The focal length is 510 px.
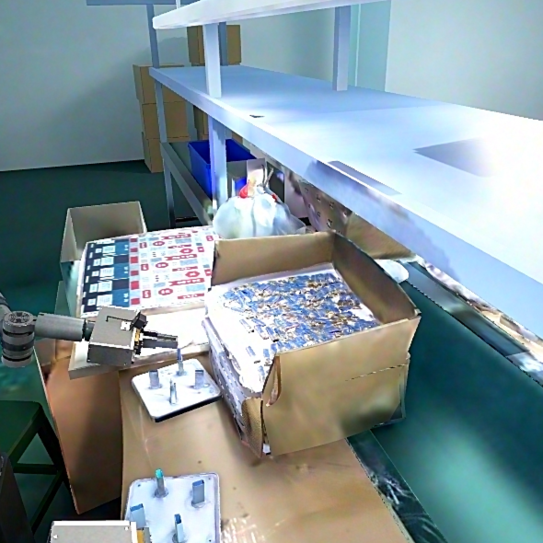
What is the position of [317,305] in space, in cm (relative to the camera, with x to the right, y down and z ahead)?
(9.7, 7.2, 108.9)

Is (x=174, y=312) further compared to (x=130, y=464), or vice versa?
(x=174, y=312)

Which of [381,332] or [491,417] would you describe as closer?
[381,332]

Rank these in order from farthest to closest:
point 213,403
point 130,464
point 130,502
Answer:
point 213,403 > point 130,464 > point 130,502

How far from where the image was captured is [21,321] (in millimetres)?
985

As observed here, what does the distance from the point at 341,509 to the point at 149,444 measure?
1.188ft

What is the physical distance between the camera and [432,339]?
126.6cm

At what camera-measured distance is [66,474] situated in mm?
1621

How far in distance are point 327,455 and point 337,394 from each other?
0.116 m

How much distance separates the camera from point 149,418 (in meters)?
0.995

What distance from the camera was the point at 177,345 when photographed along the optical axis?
1.059m

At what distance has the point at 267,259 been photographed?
1.177 m

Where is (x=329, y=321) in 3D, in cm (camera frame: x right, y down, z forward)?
(11.4, 10.0, 102.0)

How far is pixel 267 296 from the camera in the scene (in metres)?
1.118

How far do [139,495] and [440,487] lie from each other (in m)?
0.494

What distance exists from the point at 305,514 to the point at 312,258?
0.593 meters

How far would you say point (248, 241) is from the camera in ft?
3.765
